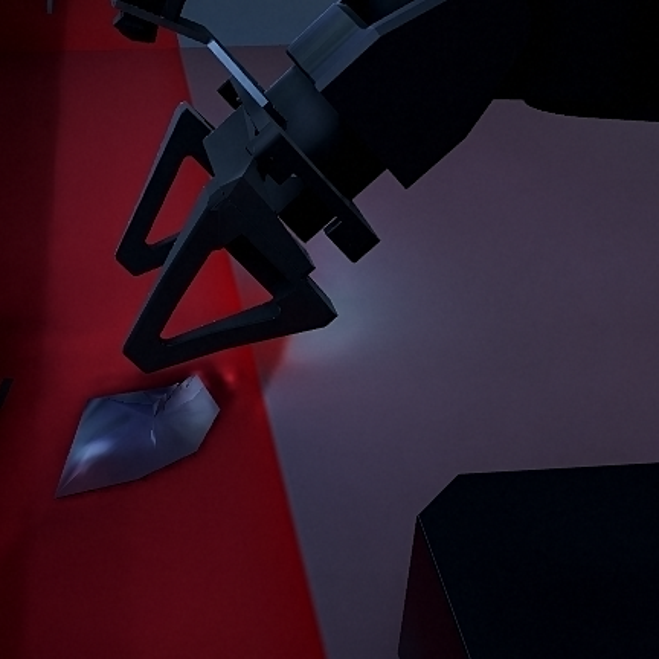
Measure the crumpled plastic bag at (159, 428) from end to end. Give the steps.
Real span ~ 22.9 cm
Edges: (70, 449), (216, 416)
Span in the image = sqrt((216 - 70)**2 + (449 - 416)**2) = 150 px
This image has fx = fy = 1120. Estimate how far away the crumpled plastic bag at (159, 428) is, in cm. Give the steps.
Distance = focal length * real span / span in the image = 1120 * 22.9 / 150 = 171.0 cm
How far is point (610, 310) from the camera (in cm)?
195.9
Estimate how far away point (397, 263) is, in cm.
209.3
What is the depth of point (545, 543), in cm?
113.0
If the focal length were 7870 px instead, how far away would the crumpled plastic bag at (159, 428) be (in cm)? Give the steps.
Distance = focal length * real span / span in the image = 7870 * 22.9 / 150 = 1201.5 cm
